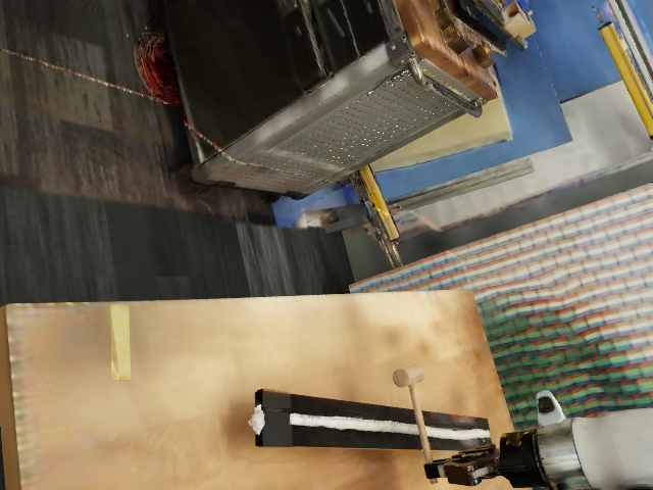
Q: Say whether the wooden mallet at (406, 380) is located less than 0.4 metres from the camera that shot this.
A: No
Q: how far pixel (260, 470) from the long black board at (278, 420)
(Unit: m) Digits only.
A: 0.081
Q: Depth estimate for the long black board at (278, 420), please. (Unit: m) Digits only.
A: 0.671
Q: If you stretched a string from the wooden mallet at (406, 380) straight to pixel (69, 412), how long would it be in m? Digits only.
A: 0.476
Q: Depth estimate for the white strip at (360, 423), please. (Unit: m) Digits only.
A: 0.782
